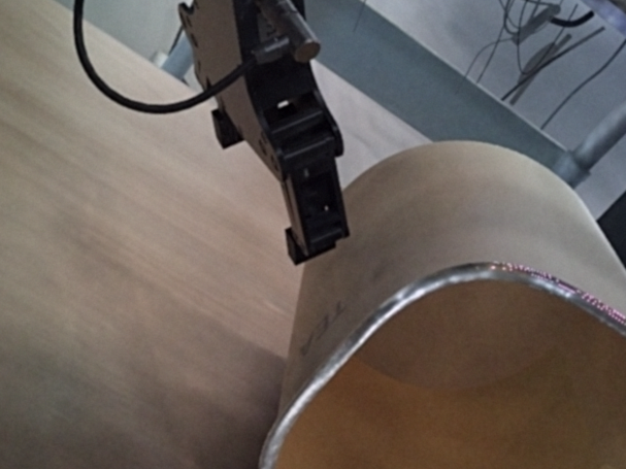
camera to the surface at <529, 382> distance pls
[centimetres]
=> 54.4 centimetres
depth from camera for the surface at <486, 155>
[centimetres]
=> 48.0 centimetres
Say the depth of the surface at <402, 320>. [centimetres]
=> 53.5 centimetres
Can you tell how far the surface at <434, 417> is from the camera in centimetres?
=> 54.3 centimetres
